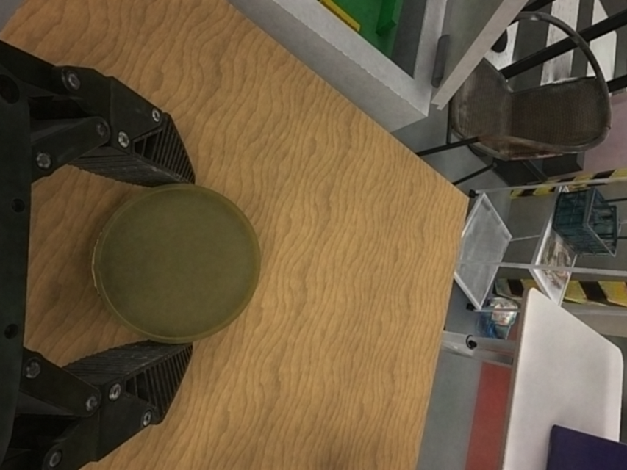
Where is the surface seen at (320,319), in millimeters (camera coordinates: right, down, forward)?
(5, 61, 252)

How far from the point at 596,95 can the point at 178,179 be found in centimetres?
181.6

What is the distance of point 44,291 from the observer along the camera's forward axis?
0.551 ft

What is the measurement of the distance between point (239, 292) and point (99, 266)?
63 millimetres

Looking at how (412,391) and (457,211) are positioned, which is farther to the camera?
(457,211)

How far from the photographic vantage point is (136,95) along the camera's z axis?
13.1 centimetres

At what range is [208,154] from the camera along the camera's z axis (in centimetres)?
21.6

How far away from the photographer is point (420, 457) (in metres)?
1.585

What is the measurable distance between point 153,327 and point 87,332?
44mm

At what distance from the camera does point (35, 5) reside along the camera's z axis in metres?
0.174

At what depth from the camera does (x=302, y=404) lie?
239mm

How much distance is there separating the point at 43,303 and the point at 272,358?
0.127m

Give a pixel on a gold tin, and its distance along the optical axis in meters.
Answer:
(211, 261), 0.174 meters

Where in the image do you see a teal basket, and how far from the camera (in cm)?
[592, 241], 148.0 cm

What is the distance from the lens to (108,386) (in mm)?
115

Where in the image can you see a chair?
(484, 117)

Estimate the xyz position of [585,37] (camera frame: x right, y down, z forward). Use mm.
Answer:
(1124, -817, 1424)

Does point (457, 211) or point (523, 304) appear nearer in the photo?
point (457, 211)

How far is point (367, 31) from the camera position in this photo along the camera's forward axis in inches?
13.50

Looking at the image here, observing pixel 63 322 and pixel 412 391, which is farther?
pixel 412 391
